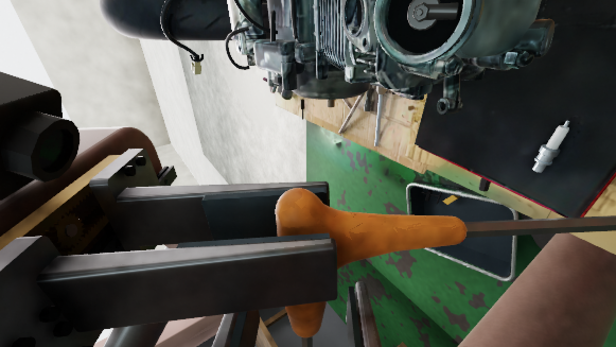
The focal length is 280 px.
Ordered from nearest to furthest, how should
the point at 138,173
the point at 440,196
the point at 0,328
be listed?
the point at 0,328 < the point at 138,173 < the point at 440,196

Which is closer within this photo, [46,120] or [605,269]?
[46,120]

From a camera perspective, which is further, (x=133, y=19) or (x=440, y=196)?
(x=440, y=196)

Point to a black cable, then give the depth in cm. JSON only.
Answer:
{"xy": [196, 66], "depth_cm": 51.0}

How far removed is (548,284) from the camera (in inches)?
22.54

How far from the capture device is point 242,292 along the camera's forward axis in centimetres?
7.8

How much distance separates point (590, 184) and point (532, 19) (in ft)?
0.742

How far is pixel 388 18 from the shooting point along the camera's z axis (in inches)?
7.01

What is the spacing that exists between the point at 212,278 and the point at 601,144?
37.9 cm

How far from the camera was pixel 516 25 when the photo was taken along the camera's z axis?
6.61 inches

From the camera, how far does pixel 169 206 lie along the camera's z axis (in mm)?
101

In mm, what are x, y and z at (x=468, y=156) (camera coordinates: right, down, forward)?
(227, -24, 389)

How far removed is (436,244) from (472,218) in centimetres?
141.4

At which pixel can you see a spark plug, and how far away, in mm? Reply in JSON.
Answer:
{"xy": [560, 134], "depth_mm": 285}

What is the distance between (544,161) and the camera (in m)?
0.303

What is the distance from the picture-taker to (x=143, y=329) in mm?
396

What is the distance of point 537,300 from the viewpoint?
0.543m

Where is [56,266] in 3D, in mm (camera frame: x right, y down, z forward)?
(-63, 24, 73)

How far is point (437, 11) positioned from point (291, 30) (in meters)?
0.236
